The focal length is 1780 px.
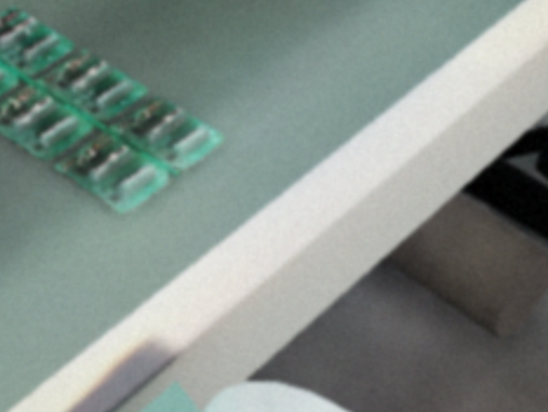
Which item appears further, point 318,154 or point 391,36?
point 391,36

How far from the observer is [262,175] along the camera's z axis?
3.789ft

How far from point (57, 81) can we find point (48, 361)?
9.66 inches

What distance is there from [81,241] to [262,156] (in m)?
0.145

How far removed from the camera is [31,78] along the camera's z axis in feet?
3.928

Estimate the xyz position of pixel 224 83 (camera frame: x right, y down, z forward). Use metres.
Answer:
(-0.034, -0.084, 1.218)

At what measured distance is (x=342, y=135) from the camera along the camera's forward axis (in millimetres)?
1193

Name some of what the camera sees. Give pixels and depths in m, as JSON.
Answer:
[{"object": "green circuit board panel", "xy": [170, 140], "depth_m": 1.163}]

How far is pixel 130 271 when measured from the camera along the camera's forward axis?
107.7 centimetres

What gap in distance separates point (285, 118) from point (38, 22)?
0.188m

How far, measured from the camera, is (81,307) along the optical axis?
1.052 meters

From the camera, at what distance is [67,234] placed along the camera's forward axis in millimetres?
1094

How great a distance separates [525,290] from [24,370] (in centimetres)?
114.4

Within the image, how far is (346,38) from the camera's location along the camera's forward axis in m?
1.272

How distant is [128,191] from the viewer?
1117mm

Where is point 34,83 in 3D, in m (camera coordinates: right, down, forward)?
(-0.160, -0.082, 1.188)
